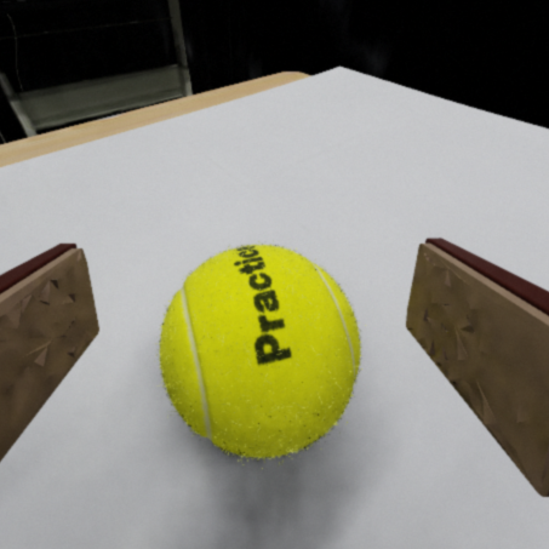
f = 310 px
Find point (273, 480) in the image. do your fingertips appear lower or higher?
higher
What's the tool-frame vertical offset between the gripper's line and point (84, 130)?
38 millimeters up
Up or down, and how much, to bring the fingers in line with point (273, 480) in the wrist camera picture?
78 millimeters down
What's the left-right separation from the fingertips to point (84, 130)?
191 millimeters left
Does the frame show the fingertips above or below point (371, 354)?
above
